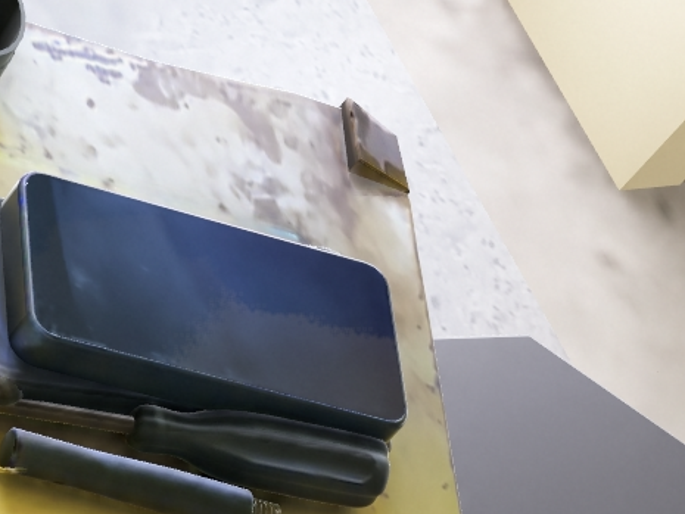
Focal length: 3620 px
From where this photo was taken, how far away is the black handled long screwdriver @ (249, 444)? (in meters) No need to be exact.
~1.2 m.
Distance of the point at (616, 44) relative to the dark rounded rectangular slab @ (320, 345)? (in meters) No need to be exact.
~1.0 m.
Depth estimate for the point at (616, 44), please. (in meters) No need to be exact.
~2.2 m.
